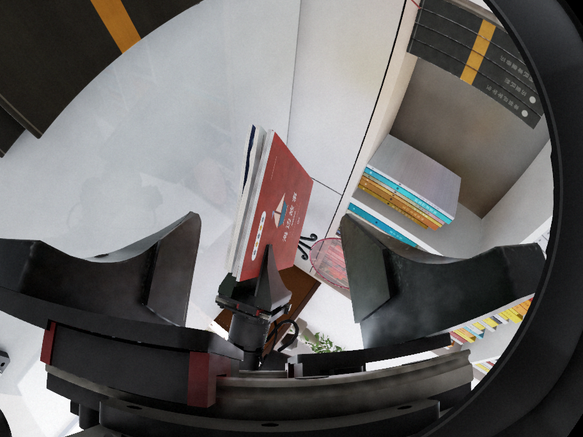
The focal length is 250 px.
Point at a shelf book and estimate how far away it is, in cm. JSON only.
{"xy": [531, 119], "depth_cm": 20.1}
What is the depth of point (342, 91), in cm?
40.2
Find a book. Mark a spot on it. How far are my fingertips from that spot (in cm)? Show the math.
Where the fingertips would meet: pixel (269, 211), depth ≈ 14.5 cm
Book: pixel (263, 154), depth ≈ 26.7 cm
Ahead = object depth - fingertip depth = 26.7 - 14.5 = 12.2 cm
Right of the fingertips ≈ -0.7 cm
Down from the fingertips ≈ -6.6 cm
Total distance = sqrt(ahead^2 + right^2 + down^2) = sqrt(12.2^2 + (-0.7)^2 + (-6.6)^2) = 13.9 cm
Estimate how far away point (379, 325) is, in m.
0.10
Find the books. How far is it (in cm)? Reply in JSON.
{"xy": [433, 203], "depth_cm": 45.4}
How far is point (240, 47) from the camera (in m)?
0.29
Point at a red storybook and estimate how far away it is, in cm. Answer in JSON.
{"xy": [270, 207], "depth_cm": 29.7}
